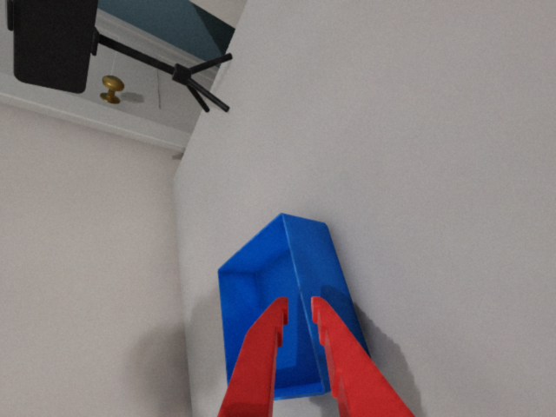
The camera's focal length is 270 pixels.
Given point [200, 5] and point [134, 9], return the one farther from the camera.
Point [134, 9]
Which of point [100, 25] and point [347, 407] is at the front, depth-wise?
Point [347, 407]
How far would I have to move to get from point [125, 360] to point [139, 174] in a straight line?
Approx. 39.2 cm
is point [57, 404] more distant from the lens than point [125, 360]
Nope
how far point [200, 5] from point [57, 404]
Approx. 106.4 cm
